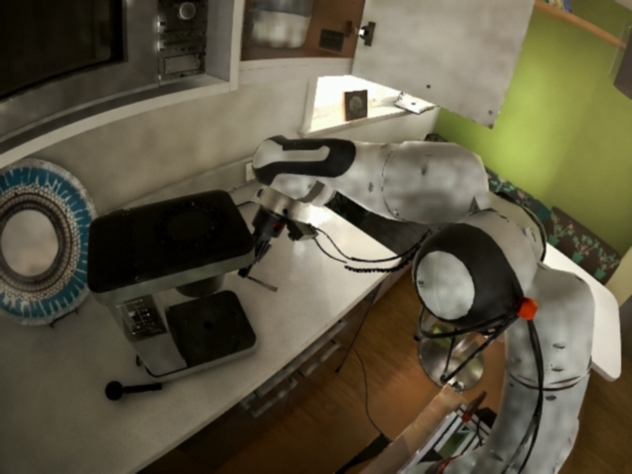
The z-distance from the camera to the black coffee scoop seen at (117, 392) is 50.4 cm.
The z-distance from the camera to pixel (319, 389) is 146.7 cm.
The z-distance from the camera to pixel (258, 434) is 106.4 cm.
